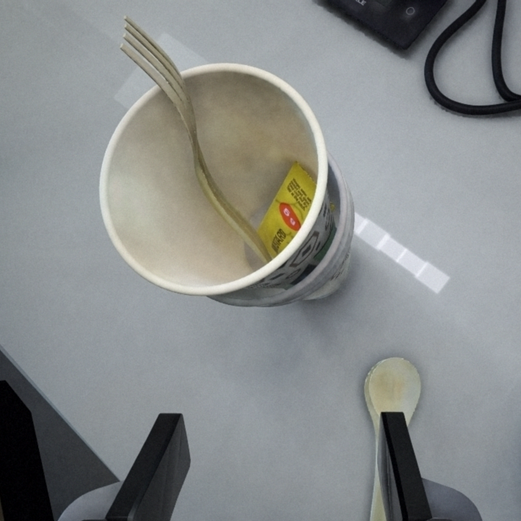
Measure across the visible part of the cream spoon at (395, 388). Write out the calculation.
Physical size: about 3.6 cm
Edge pixels: (369, 381), (419, 396)
Size in the image = sqrt((419 - 369)^2 + (396 - 381)^2) = 52 px
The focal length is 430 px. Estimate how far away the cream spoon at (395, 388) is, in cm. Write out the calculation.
Distance from the camera = focal length * physical size / size in the image = 430 * 3.6 / 52 = 29.8 cm
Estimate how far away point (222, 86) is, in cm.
17.1
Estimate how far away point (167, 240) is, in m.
0.192
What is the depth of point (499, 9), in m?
0.315
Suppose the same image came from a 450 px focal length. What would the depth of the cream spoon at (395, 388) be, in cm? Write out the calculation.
Distance from the camera = focal length * physical size / size in the image = 450 * 3.6 / 52 = 31.2 cm
